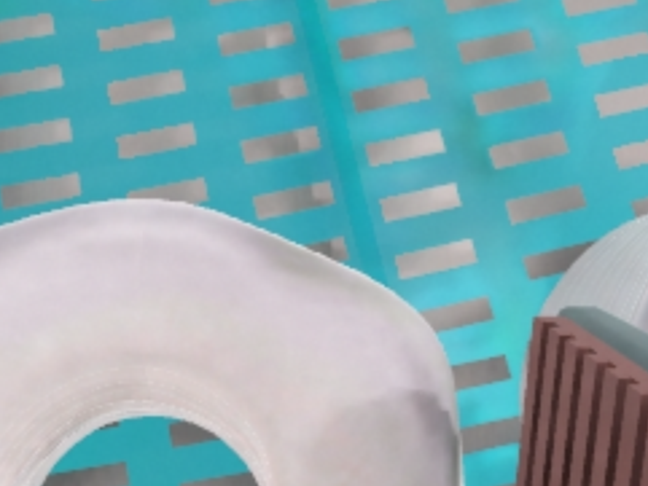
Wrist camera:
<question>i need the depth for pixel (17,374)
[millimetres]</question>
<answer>102 millimetres.</answer>
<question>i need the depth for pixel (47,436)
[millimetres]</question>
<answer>117 millimetres.</answer>
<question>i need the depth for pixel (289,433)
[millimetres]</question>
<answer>111 millimetres.</answer>
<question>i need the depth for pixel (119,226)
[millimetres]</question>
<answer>110 millimetres.</answer>
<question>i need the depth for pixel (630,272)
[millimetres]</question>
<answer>151 millimetres.</answer>
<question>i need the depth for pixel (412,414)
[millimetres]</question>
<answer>112 millimetres.</answer>
